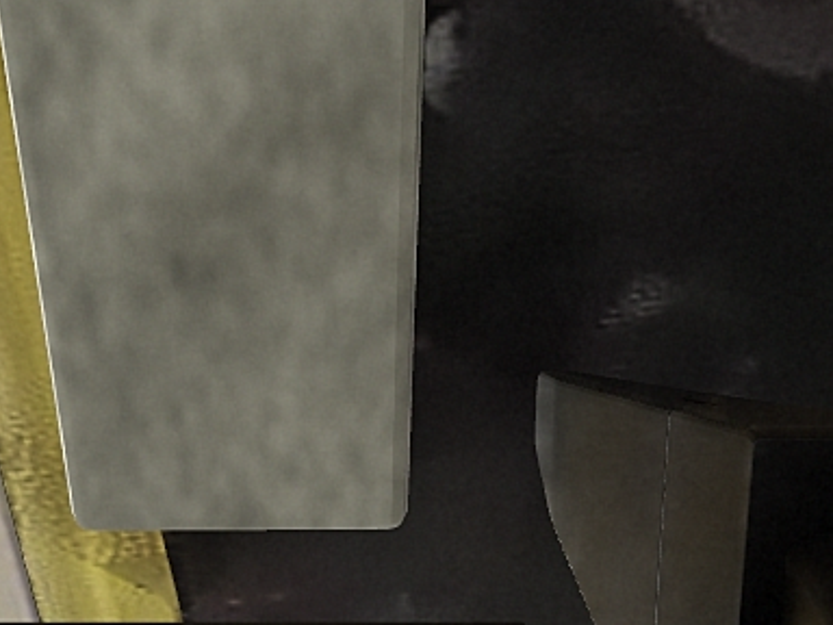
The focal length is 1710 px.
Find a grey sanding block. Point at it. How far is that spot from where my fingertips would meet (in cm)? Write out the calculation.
Where the fingertips would meet: at (228, 399), depth ≈ 21.8 cm
Grey sanding block: at (194, 68), depth ≈ 21.0 cm
Forward = object depth - fingertip depth = 21.0 - 21.8 = -0.8 cm
Right of the fingertips ≈ -0.4 cm
Down from the fingertips ≈ -4.2 cm
Straight-line distance = √(forward² + right² + down²) = √((-0.8)² + (-0.4)² + (-4.2)²) = 4.3 cm
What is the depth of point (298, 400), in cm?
24.6
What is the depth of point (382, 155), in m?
0.218
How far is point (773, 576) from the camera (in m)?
0.146
